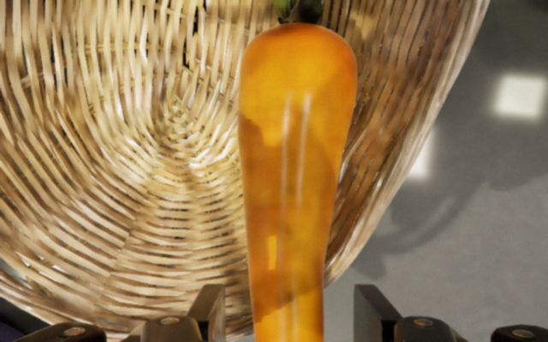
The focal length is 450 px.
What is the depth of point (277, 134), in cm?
13.1
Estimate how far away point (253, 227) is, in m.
0.136
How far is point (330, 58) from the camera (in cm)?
13.2
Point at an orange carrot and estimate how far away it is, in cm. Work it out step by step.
Pixel: (299, 167)
Edges: (240, 169), (338, 172)
Apparent span = sqrt((338 - 240)**2 + (172 - 169)**2) = 98 px
Real span ~ 3.1 cm
Depth = focal length * real span / apparent span = 450 * 3.1 / 98 = 14.2 cm
